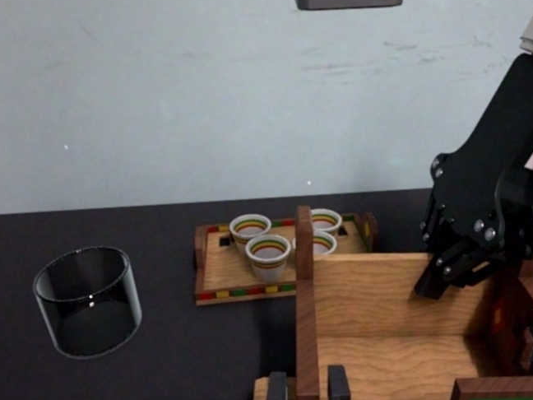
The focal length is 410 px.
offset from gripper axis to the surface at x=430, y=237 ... right: 80 mm, up: 40 mm
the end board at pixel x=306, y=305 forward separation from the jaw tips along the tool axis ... 33 mm
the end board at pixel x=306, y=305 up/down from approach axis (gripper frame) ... up: 20 mm
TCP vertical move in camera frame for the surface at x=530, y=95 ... up
